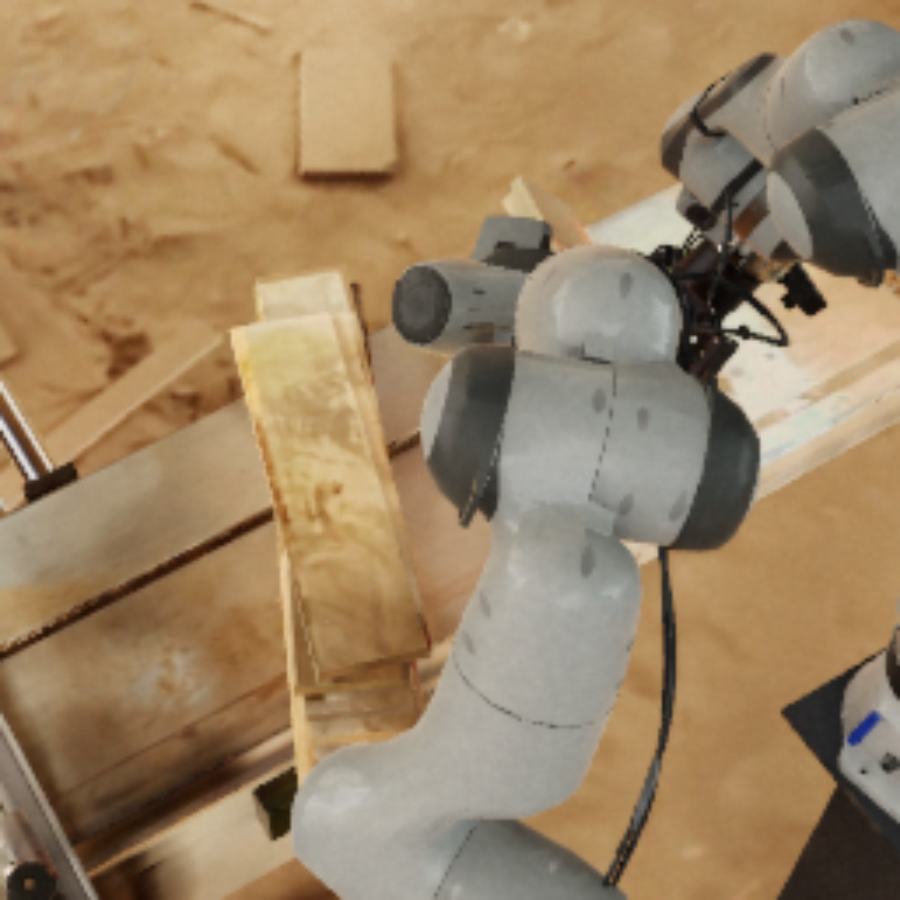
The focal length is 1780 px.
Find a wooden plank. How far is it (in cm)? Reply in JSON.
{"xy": [306, 285], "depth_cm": 179.2}
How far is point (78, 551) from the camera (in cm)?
180.3
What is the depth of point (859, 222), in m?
1.215
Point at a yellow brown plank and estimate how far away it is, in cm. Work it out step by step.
Location: (341, 541)
Opposite edges: (273, 506), (378, 480)
Apparent span = √((378 − 273)² + (506 − 480)²) = 108 px
Actual span ≈ 9.9 cm
Depth = focal length × actual span / apparent span = 1780 × 9.9 / 108 = 163.2 cm
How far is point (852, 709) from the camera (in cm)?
163.5
